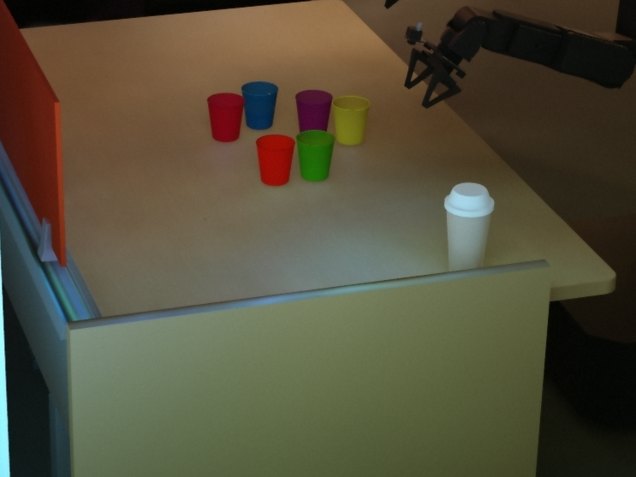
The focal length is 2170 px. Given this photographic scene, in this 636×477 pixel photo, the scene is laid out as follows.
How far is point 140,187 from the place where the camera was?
4189 millimetres

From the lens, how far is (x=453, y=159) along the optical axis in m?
4.34

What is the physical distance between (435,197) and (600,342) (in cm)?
73.7

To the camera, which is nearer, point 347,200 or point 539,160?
point 347,200

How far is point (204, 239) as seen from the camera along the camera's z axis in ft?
13.10

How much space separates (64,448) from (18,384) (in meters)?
1.18

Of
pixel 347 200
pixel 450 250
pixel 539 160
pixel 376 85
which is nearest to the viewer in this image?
pixel 450 250

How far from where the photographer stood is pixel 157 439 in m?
3.67

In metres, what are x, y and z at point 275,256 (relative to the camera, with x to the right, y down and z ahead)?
(-0.078, 0.033, 3.937)

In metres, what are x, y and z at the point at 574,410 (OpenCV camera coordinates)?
(0.581, 0.389, 4.904)

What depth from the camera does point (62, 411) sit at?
3.71m

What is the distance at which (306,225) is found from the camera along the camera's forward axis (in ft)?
13.31

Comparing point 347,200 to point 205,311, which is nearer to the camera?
point 205,311

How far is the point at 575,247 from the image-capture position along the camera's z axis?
399.7cm

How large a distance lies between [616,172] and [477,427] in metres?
2.35

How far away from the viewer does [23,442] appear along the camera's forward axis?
4.73 metres

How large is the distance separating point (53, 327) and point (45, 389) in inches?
50.12
